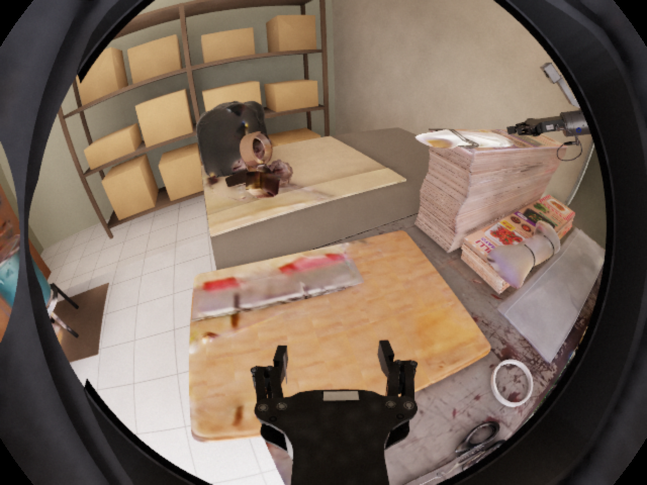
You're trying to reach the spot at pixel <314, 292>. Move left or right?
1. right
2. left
2. left
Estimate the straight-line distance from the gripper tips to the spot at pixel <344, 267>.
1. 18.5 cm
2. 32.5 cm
2. 32.5 cm
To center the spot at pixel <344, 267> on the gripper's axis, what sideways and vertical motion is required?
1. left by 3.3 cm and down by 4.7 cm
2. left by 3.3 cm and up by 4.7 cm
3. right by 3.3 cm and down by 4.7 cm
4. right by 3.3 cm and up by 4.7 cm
3. right by 3.3 cm and down by 4.7 cm
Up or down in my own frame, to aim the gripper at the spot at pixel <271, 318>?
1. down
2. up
1. down
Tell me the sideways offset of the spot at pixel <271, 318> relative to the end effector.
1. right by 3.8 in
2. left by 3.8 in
2. left by 3.8 in
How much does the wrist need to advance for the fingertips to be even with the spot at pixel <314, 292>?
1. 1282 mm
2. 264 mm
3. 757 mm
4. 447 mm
2. 264 mm
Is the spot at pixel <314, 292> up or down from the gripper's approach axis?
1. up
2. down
2. down
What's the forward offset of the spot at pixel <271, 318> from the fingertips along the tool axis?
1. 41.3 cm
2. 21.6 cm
2. 21.6 cm
